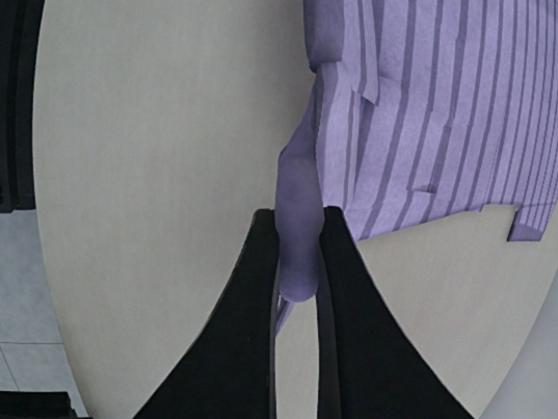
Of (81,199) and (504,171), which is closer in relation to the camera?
(81,199)

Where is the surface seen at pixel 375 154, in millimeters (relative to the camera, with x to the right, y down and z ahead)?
(51, -29, 168)

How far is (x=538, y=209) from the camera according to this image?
0.311 meters

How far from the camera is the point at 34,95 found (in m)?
0.106

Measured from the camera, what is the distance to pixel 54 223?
12.6 centimetres

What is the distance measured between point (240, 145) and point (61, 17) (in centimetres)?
10.1

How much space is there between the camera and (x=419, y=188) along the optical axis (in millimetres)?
201

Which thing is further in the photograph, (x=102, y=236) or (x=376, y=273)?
(x=376, y=273)

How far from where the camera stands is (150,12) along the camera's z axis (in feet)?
0.379

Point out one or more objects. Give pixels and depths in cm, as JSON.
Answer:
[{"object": "striped purple garment", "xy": [455, 130], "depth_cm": 20.2}]

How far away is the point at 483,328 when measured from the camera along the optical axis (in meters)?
0.349

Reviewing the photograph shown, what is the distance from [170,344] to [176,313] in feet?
0.073

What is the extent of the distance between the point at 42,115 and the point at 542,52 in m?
0.403

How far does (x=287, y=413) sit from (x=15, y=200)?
2.094 feet

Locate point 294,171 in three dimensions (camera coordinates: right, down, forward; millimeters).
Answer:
(4, -10, 83)

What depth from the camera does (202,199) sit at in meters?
0.153

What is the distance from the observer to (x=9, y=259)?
2.430 ft

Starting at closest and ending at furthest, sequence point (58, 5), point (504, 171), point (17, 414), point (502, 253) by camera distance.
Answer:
1. point (58, 5)
2. point (17, 414)
3. point (504, 171)
4. point (502, 253)
